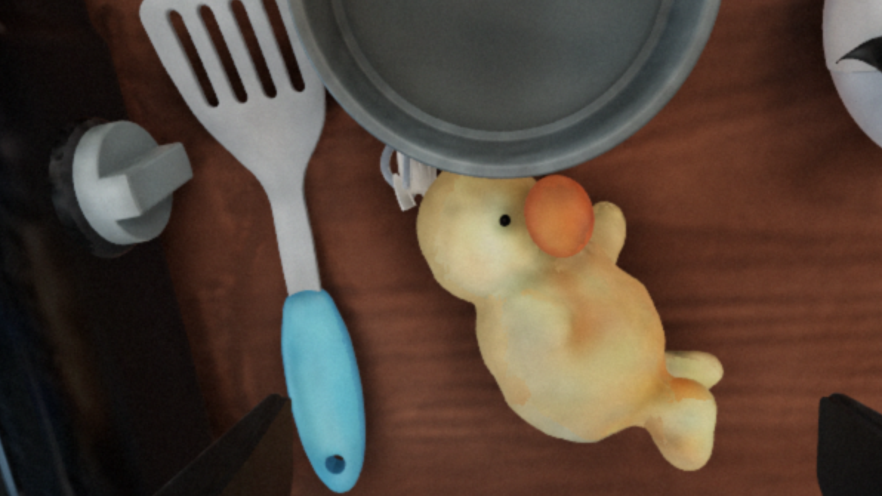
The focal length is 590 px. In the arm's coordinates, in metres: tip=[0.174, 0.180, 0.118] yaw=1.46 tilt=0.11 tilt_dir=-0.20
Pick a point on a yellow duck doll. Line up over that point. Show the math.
Yellow duck doll: at (554, 261)
Spot straight below the gripper: (524, 302)
Offset right in the picture ≈ 0.007 m
Offset up in the picture ≈ 0.006 m
Picture right, in the arm's axes = (cos(yaw), sin(yaw)) = (cos(1.46), sin(1.46)) = (0.111, 0.994)
Picture up, in the arm's axes = (-sin(yaw), cos(yaw)) = (-0.994, 0.111)
Move = offset right × picture right + offset up × picture up = 0.007 × (0.111, 0.994) + 0.006 × (-0.994, 0.111) = (-0.005, 0.008) m
Goal = tip + move = (0.174, 0.180) + (-0.005, 0.008) = (0.169, 0.188) m
Length of the move = √((-0.005)² + 0.008²) = 0.009 m
Lined up before the move (within 0.02 m)? 0.009 < 0.02, so yes
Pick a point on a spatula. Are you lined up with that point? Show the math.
Spatula: at (321, 362)
Spot straight below the gripper: (524, 302)
Offset right in the picture ≈ -0.047 m
Offset up in the picture ≈ -0.025 m
Picture right, in the arm's axes = (cos(yaw), sin(yaw)) = (cos(1.46), sin(1.46)) = (0.111, 0.994)
Picture up, in the arm's axes = (-sin(yaw), cos(yaw)) = (-0.994, 0.111)
Move = offset right × picture right + offset up × picture up = -0.047 × (0.111, 0.994) + (-0.025) × (-0.994, 0.111) = (0.020, -0.049) m
Goal = tip + move = (0.174, 0.180) + (0.020, -0.049) = (0.194, 0.131) m
Length of the move = √(0.020² + (-0.049)²) = 0.053 m
Lined up (within 0.02 m)? 0.053 ≥ 0.02, so no
